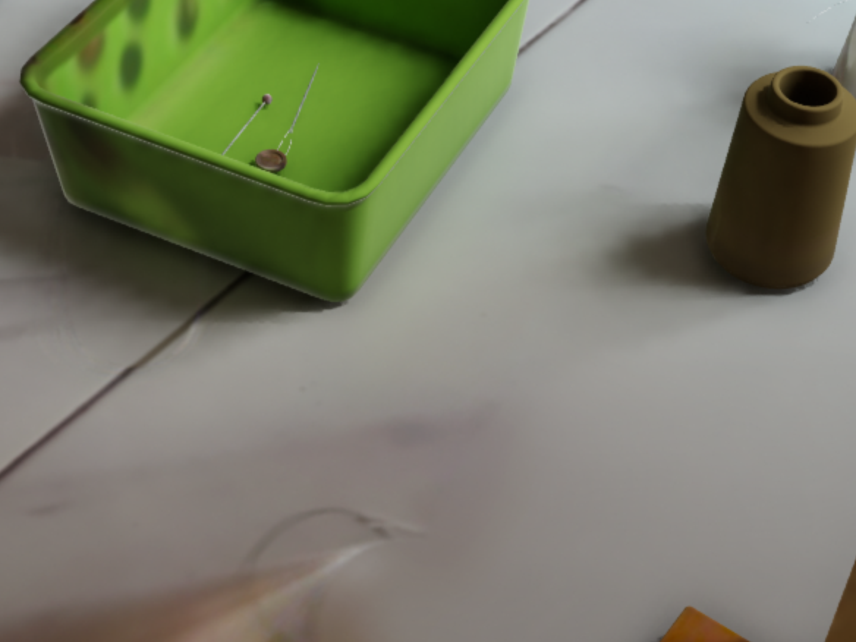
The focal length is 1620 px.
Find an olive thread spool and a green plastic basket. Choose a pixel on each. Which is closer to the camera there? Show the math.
Olive thread spool: pixel (761, 210), depth ≈ 52.5 cm
Green plastic basket: pixel (210, 0), depth ≈ 59.8 cm
Comparison: 52.5 < 59.8
Closer to the camera: olive thread spool
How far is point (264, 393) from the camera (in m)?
0.498
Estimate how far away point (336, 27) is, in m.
0.622
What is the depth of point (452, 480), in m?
0.482
